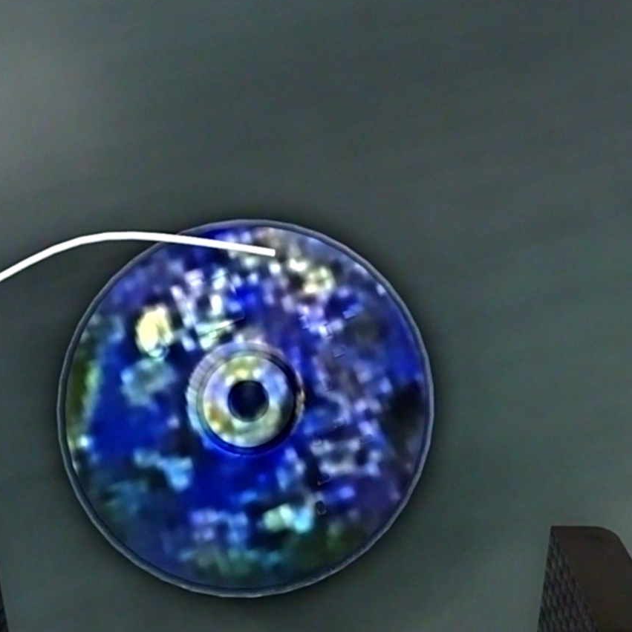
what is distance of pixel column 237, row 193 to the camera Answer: Roughly 158 millimetres.
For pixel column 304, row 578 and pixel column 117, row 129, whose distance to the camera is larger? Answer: Pixel column 117, row 129, I'd say.
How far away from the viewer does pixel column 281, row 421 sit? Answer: About 134 millimetres from the camera.
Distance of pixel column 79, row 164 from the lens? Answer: 160 millimetres.
